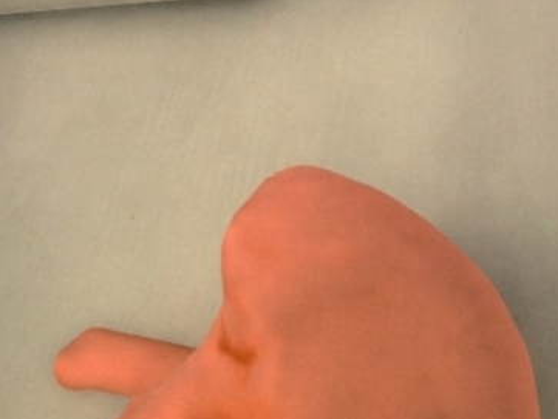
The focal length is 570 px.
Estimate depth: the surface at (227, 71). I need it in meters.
0.267 m.
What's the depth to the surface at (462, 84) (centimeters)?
21.8 cm.
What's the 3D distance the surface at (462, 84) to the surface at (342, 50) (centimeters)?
5.8 cm.
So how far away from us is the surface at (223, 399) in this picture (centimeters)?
12.2 cm.
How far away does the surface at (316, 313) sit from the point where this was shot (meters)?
0.107 m.
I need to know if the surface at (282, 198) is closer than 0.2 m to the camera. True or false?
True.
